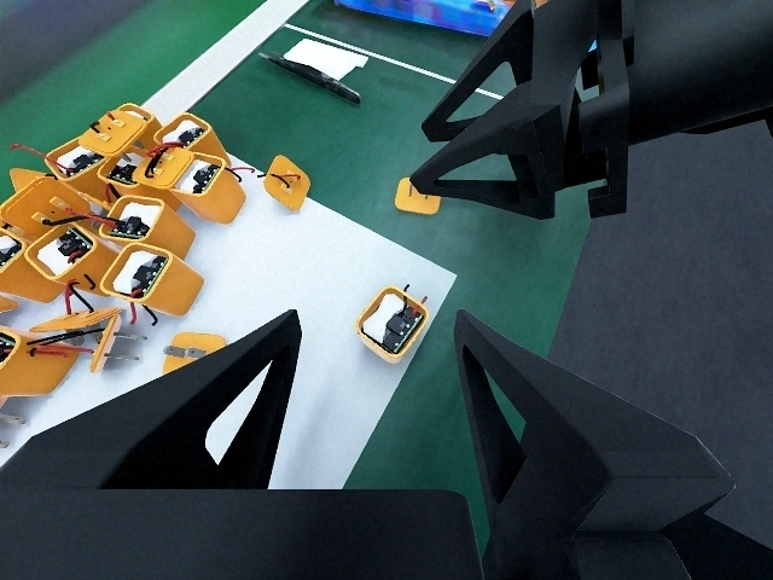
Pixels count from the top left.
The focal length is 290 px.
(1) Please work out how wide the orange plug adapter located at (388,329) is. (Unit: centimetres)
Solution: 3.2 cm.
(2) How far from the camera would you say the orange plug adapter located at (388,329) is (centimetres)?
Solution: 15.7 cm.
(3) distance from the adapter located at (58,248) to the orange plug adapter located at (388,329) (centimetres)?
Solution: 20.3 cm.
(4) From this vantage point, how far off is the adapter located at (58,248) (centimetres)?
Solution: 17.2 cm.
